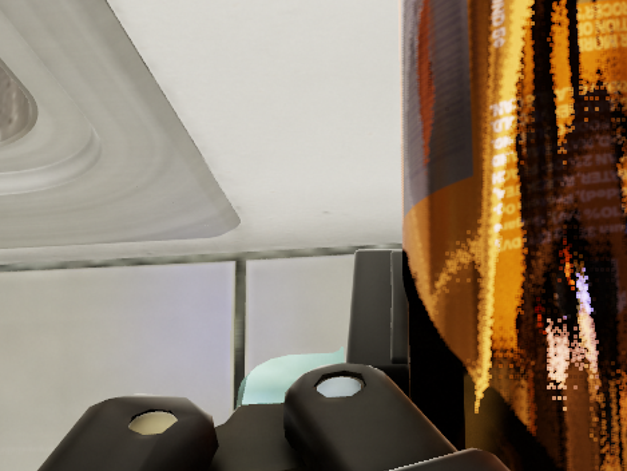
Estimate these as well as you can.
Checking: how far is point x=379, y=82 from my camera right now?
A. 429 mm
B. 262 mm
A. 429 mm

Determine the additional camera distance of point x=11, y=341 over point x=483, y=327.
A. 241 mm
B. 486 mm
B. 486 mm

Compute the depth of point x=515, y=431 in camera coordinates.
A. 83 mm
B. 124 mm
C. 186 mm
B. 124 mm

Estimate how far from the lens point x=407, y=171 is.
A. 536 mm
B. 150 mm
C. 79 mm
D. 284 mm
B. 150 mm

I'd like the distance from the camera to point x=88, y=305.
A. 75 mm
B. 616 mm
C. 306 mm
D. 152 mm
B. 616 mm

From the camera, how far is point x=177, y=60?
A. 209 mm
B. 105 mm
C. 53 mm
D. 414 mm
D. 414 mm

